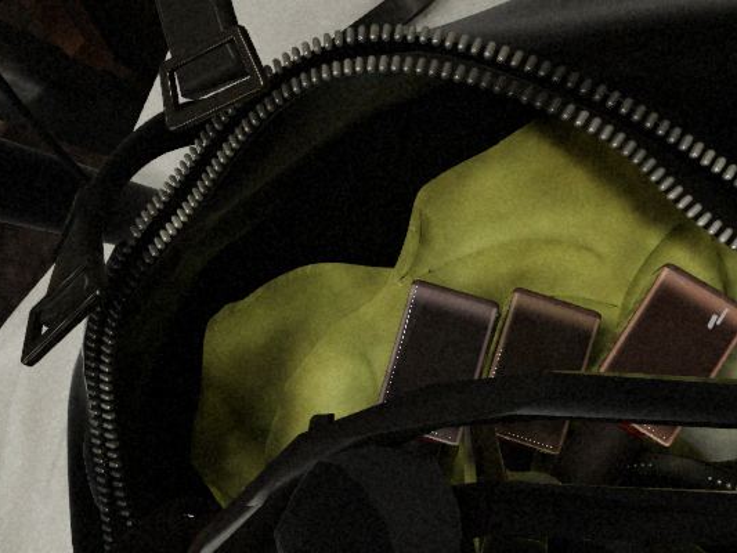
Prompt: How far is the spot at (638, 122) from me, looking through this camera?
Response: 0.146 metres

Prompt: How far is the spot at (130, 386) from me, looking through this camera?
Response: 0.294 metres

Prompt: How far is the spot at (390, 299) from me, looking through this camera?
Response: 0.267 metres

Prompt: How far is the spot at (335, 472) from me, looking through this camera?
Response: 0.081 metres

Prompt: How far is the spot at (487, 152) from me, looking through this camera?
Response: 0.276 metres

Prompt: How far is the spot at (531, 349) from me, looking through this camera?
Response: 0.235 metres

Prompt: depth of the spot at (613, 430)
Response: 0.223 metres

